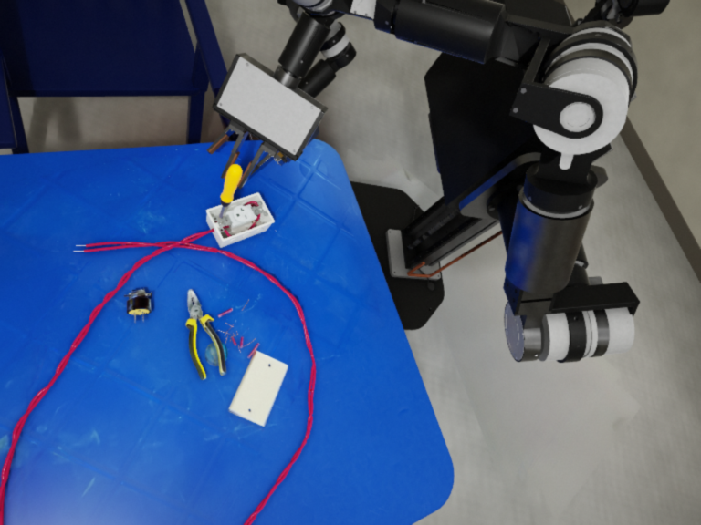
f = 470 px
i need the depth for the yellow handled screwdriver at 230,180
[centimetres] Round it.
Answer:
Close to 72 centimetres.
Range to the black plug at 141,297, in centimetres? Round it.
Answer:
Close to 77 centimetres.
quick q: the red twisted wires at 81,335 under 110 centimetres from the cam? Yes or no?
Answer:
Yes.
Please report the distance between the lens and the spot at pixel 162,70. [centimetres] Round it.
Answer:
About 135 centimetres from the camera.
